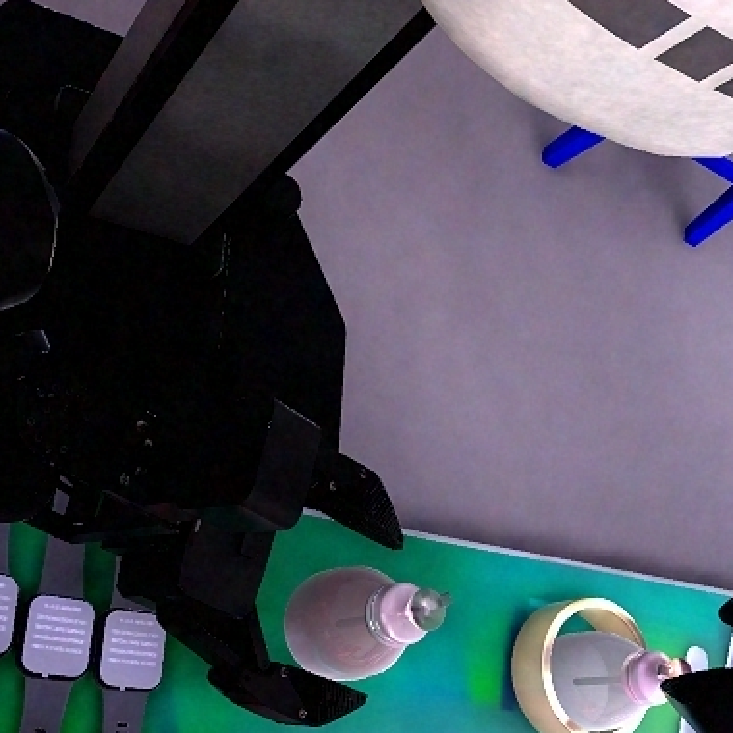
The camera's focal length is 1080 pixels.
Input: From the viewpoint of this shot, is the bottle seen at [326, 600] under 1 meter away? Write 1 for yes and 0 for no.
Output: 1
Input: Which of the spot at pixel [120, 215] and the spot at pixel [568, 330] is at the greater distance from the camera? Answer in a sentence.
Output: The spot at pixel [568, 330] is farther.
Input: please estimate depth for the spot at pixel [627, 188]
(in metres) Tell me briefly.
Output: Depth: 2.041 meters.
